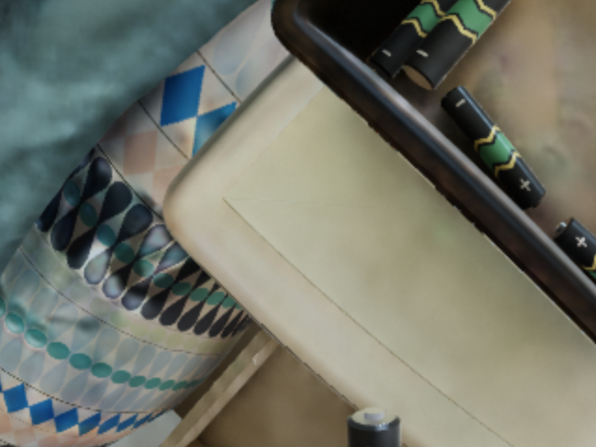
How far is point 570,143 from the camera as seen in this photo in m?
0.120

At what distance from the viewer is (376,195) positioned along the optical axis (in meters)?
0.162

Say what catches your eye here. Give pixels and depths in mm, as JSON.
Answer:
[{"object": "small battery", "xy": [484, 131], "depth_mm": 119}]

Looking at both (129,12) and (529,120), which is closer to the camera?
(529,120)

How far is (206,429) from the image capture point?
33.1cm

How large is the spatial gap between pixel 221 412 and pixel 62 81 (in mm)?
265

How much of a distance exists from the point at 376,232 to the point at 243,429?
23.9 centimetres

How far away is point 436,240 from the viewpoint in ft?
0.513

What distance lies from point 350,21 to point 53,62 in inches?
4.79

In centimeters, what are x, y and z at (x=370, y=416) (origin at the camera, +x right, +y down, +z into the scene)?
(1.2, 3.4, 7.4)

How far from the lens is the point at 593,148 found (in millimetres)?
118

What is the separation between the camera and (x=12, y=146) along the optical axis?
0.174m

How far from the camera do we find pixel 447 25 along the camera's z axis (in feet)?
0.392

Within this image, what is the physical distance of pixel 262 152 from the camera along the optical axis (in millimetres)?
173

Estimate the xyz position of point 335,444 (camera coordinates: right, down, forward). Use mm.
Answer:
(22, 167, 310)

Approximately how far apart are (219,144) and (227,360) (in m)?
0.765

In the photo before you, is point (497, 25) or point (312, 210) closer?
point (497, 25)
